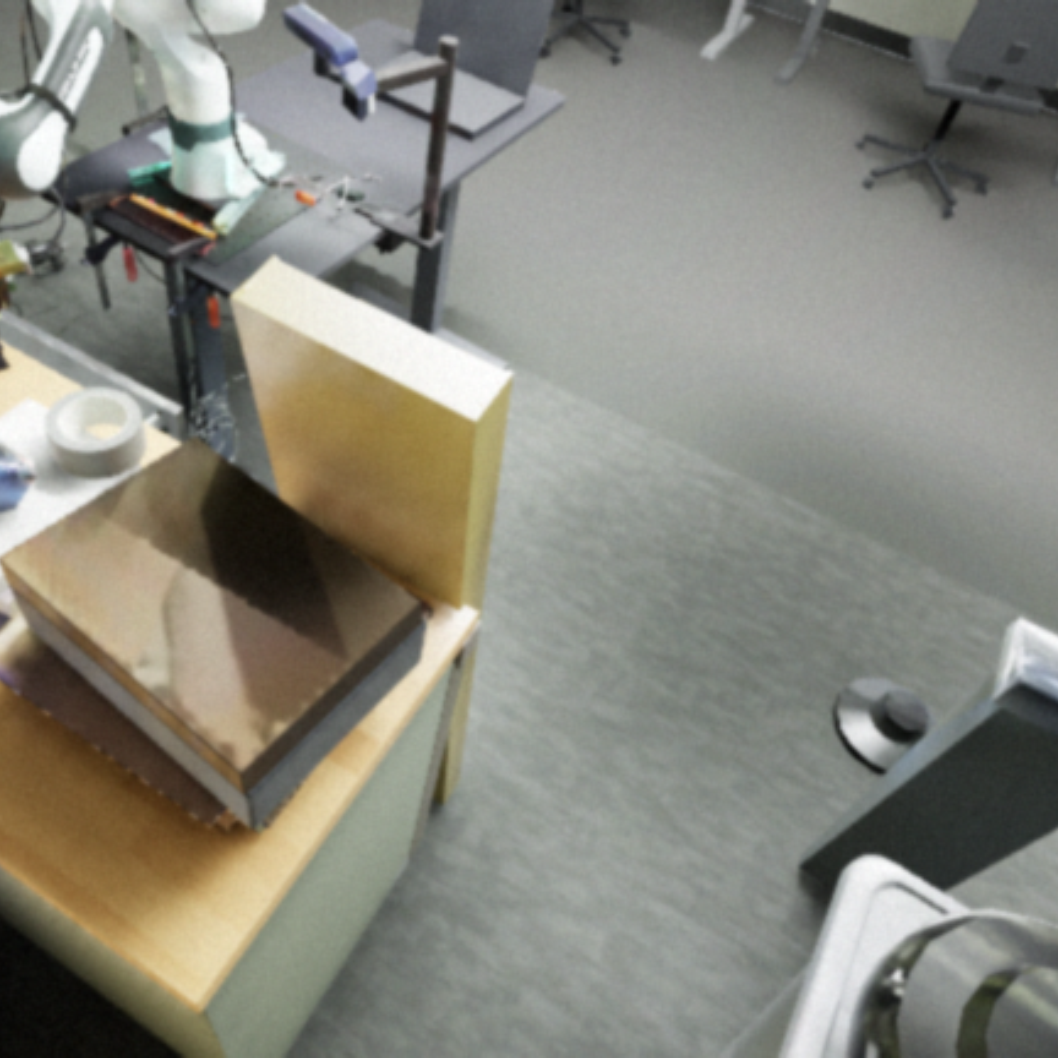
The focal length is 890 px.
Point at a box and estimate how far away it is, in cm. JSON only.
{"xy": [285, 613], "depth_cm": 83.2}
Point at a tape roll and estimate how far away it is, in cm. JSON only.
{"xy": [67, 407], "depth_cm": 104.3}
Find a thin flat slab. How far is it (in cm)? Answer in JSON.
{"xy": [1, 650], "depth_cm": 90.0}
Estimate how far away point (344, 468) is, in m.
0.96
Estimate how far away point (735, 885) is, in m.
1.88
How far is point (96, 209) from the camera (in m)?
1.70
